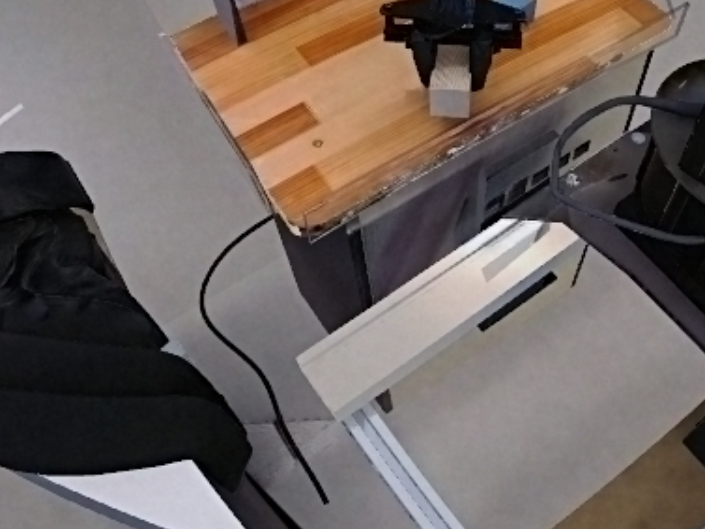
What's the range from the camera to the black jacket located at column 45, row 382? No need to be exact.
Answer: approx. 19 inches
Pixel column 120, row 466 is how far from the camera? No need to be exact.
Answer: approx. 18 inches
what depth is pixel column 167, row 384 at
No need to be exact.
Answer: approx. 19 inches
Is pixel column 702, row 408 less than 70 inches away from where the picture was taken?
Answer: yes
